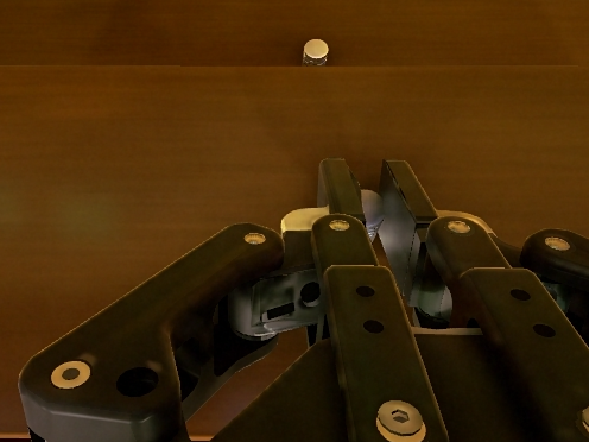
> I want the one farther from the camera, pixel (x=21, y=128) or pixel (x=356, y=229).
Pixel (x=21, y=128)
> Along the viewing direction, how far away is pixel (x=62, y=399)?
Around 7.8 cm
> Am I right that pixel (x=154, y=412) is closer to the camera than pixel (x=120, y=209), or not? Yes or no?
Yes
> i need the depth for pixel (x=296, y=10)
Around 31.6 cm
